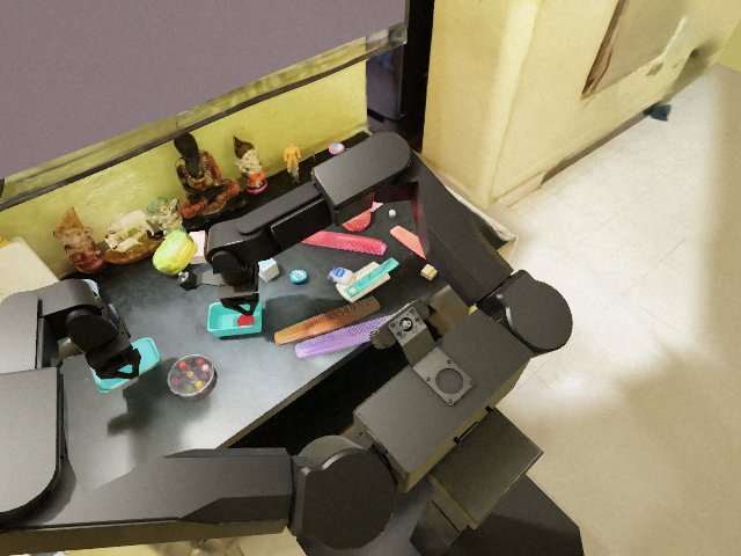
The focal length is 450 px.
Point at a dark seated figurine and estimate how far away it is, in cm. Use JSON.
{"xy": [205, 173], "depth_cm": 107.8}
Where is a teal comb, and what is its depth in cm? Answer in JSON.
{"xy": [388, 264], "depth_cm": 104.8}
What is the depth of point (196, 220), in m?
1.126
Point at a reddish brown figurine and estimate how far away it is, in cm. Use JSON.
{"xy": [68, 222], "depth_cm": 94.9}
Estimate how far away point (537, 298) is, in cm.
73.0
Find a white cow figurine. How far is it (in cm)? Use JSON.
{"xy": [124, 240], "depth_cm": 104.4}
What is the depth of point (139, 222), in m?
1.033
